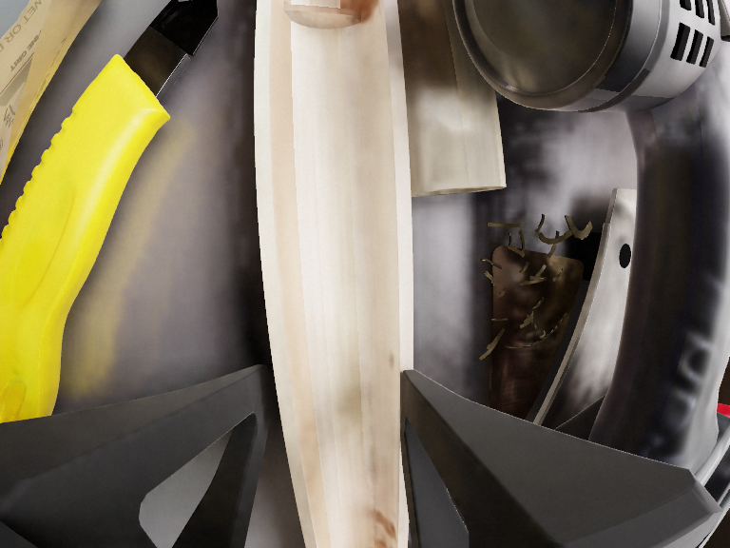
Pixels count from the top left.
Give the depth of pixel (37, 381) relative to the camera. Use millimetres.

approximately 64 millimetres

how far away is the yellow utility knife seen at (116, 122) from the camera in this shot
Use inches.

approximately 2.6 inches

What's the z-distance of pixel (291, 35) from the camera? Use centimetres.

approximately 8.1 centimetres

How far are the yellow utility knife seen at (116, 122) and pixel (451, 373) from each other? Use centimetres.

approximately 13.0 centimetres

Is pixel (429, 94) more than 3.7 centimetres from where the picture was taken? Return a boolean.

true

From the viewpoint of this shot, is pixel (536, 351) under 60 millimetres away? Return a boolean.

false

